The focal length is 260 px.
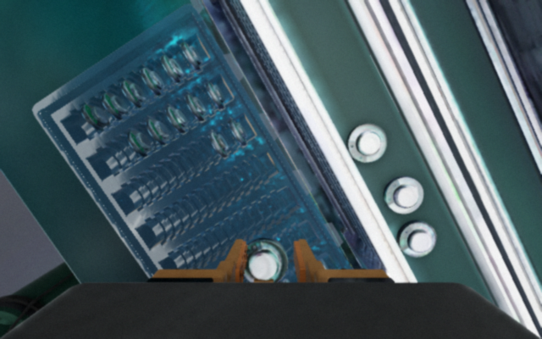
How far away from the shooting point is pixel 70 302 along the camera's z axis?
76 mm

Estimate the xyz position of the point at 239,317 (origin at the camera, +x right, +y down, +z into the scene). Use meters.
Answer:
(-0.008, 0.039, 0.069)

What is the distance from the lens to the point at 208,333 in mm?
64

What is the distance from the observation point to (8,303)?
1.494ft

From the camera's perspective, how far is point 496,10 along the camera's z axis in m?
0.313

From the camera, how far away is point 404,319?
0.068m

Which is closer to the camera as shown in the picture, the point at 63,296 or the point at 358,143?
the point at 63,296

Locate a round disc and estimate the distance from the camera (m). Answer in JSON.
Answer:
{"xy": [218, 94], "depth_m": 0.284}

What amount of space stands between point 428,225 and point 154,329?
235 mm

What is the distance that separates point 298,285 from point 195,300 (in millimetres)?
32

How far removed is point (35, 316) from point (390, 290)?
0.100m

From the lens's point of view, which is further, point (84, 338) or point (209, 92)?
point (209, 92)

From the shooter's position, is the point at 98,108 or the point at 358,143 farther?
the point at 98,108

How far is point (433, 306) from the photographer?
0.074 meters

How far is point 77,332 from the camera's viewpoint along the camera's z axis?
6.4 cm

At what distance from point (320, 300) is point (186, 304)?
38 mm

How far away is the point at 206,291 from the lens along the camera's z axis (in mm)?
81

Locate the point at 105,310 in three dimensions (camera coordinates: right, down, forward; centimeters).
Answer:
(-4.5, 3.8, 7.2)
